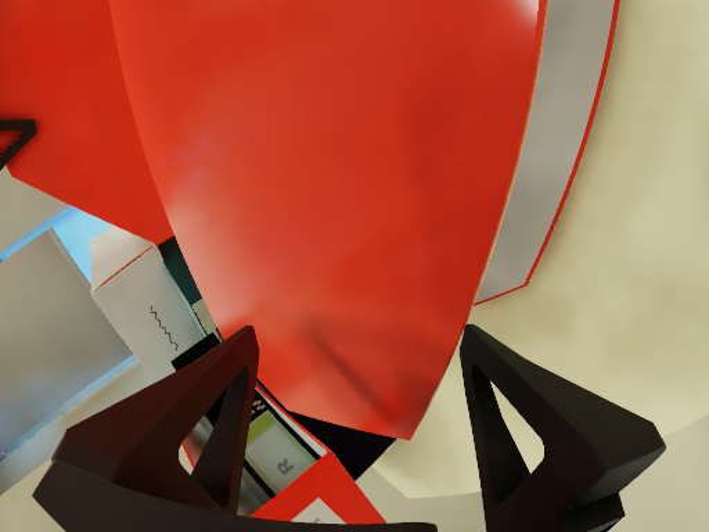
**Question:** Of point (515,423) and point (11,197), which one is farther from the camera?
**Answer:** point (11,197)

**Question:** Can you tell how far point (704,187) is from the camera (cm)? Leave out the unit.
**Answer:** 8

**Question:** Calculate the distance from point (704,187) to point (2,369). Report lengths in cm. Leave out the unit.
**Answer:** 190

**Question:** Tell which is farther away: point (276,291) or point (223,370).
**Answer:** point (276,291)

**Question:** Given point (2,369) and point (684,348), return the one closer to the camera.
**Answer:** point (684,348)

